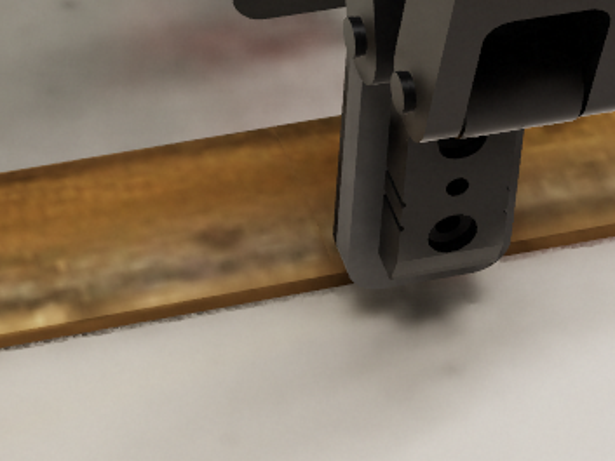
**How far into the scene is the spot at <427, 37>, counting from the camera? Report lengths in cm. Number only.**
38.6

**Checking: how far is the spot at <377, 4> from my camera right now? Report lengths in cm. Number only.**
40.6

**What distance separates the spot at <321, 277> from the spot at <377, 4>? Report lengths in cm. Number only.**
5.8

